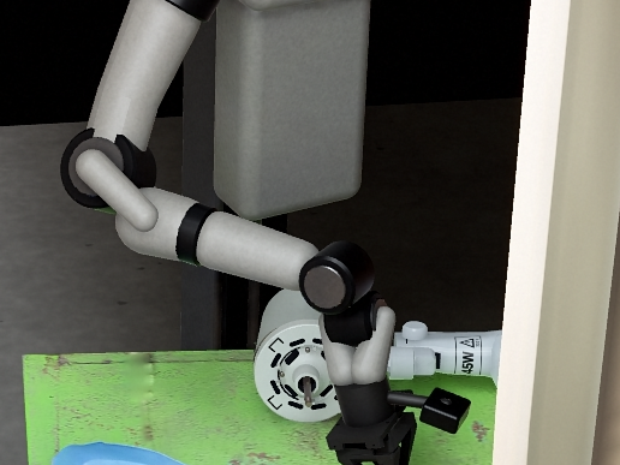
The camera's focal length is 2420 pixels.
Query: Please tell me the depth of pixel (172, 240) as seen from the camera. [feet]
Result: 8.3
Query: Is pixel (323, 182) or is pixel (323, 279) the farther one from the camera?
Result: pixel (323, 182)
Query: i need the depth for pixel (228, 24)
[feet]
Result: 9.1
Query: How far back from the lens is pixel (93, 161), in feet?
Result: 8.3
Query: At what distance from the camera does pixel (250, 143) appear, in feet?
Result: 9.2
